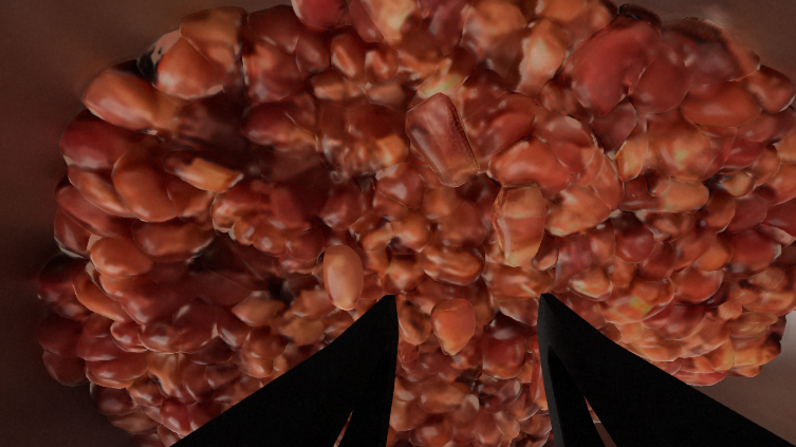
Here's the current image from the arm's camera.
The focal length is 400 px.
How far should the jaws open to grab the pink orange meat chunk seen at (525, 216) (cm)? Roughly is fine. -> Around 2 cm.
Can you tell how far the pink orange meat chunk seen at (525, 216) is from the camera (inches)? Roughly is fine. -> Around 7 in.
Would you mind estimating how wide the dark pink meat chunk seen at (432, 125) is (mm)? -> Around 20 mm.
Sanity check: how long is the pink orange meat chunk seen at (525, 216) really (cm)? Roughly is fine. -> Around 4 cm.
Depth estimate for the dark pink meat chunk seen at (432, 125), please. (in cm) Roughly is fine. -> Around 15 cm.
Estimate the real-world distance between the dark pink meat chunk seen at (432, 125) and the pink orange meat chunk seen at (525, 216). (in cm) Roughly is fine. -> Around 5 cm.
